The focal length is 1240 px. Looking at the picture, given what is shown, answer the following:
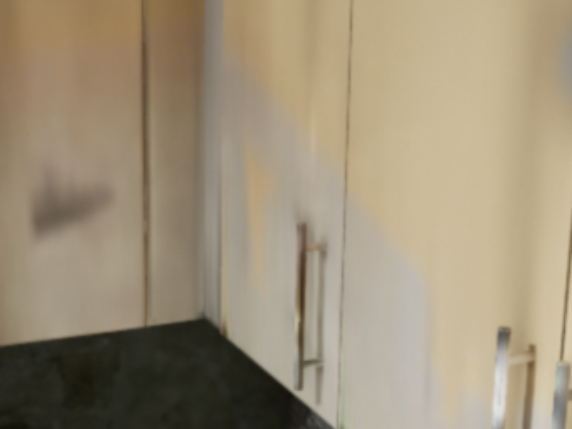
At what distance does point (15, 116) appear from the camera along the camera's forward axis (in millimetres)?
1638

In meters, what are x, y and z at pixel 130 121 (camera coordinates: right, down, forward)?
(-0.210, -0.127, 1.705)

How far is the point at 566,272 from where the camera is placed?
40.56 inches

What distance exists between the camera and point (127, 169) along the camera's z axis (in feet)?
5.64

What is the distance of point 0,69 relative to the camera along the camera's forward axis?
5.300ft

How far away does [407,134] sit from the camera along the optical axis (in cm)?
124.5

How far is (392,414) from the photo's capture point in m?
1.33

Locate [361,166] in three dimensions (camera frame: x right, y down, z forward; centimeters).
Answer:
(8.1, -5.2, 134.1)

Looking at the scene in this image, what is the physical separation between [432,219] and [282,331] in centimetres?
40.8

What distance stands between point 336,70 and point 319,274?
245mm

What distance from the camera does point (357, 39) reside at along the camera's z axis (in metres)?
1.32

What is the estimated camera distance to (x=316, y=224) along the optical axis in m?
1.45

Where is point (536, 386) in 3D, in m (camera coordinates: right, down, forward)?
(0.220, 0.151, 1.084)

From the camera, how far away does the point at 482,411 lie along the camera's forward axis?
1166mm
